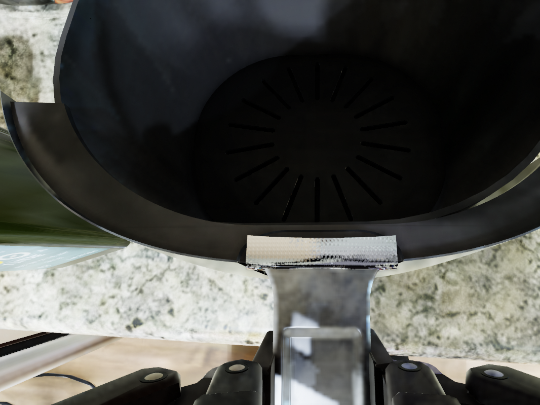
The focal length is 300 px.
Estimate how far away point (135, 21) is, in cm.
16.7
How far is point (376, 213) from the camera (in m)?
0.22
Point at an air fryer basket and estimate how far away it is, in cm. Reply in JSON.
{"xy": [315, 123], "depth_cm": 24.6}
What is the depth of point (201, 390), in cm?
7.5
